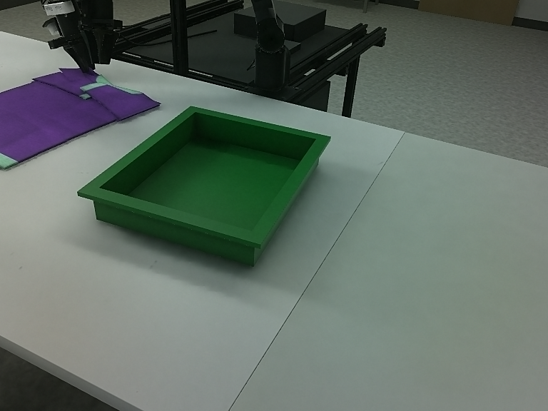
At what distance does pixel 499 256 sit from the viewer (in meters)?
0.765

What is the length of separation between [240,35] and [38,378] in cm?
123.2

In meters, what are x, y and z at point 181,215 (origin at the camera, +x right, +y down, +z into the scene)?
(-0.129, 0.013, 0.709)

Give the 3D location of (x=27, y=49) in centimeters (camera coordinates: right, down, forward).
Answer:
(-67.4, -42.6, 138.6)

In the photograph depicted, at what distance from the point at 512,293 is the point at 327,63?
95.1 centimetres

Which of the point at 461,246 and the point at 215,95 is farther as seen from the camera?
the point at 215,95

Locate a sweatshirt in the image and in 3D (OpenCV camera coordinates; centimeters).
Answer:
(36, 120), at (-48.4, -17.2, 103.0)

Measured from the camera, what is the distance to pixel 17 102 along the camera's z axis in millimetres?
1097

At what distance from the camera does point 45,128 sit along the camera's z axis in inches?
39.65

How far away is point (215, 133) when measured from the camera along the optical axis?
39.23 inches

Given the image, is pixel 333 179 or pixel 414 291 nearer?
pixel 414 291

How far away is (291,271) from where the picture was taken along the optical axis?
0.710 meters

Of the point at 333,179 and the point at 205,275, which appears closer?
the point at 205,275

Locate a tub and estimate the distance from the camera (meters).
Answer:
(193, 186), 0.865 meters

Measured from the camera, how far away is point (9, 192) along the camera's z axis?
0.829 m

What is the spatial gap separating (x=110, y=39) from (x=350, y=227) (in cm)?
69.5

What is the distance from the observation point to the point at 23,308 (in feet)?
2.057

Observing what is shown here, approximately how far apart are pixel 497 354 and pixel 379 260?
0.200 m

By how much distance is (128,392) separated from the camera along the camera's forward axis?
540 mm
